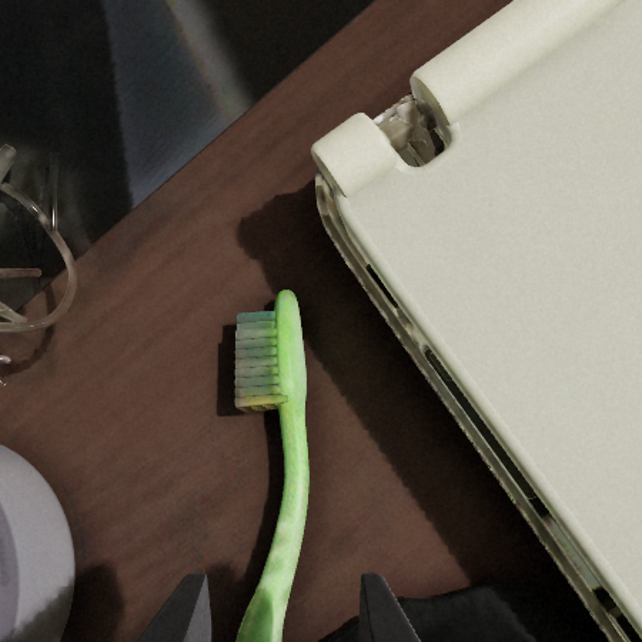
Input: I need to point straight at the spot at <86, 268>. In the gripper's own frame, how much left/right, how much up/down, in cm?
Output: left: 5.7 cm, up: 1.5 cm
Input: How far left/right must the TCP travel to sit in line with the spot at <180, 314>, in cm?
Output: left: 3.0 cm
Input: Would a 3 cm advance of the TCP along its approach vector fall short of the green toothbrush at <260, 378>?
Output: yes
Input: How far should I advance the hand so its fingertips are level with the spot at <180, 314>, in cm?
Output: around 8.8 cm
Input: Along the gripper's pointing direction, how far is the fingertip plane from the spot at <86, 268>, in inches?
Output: around 4.0 in
